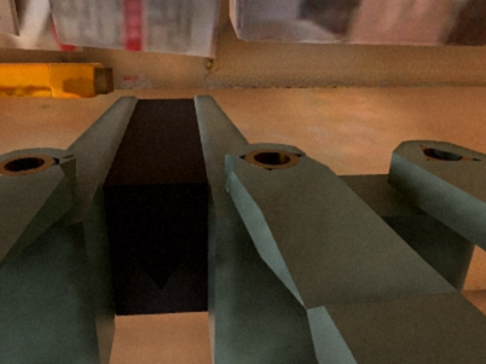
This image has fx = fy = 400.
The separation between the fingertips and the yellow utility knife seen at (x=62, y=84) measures 3.7 inches.
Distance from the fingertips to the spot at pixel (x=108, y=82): 3.7 inches.
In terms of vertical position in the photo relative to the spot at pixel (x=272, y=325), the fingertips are further up.
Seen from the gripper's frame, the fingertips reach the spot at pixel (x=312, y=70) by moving 2.8 inches to the right, 0.0 inches up and 4.1 inches forward.
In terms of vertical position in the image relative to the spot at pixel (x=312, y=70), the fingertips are further down.
